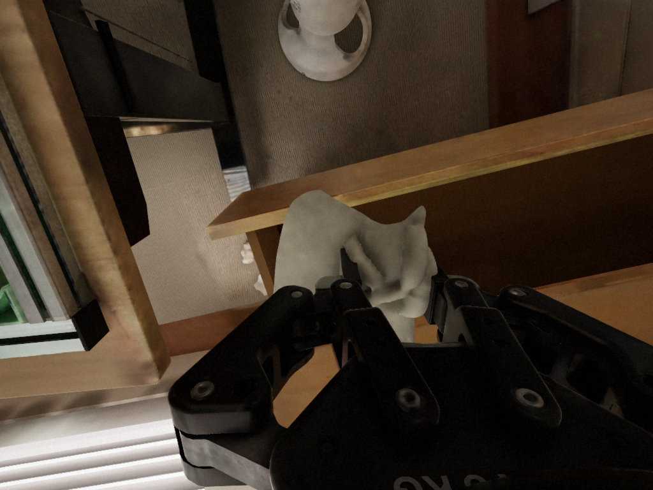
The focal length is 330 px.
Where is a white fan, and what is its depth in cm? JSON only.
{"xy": [316, 49], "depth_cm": 80.2}
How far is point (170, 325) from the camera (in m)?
1.255
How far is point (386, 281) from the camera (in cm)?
15.0
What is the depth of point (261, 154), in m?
1.027
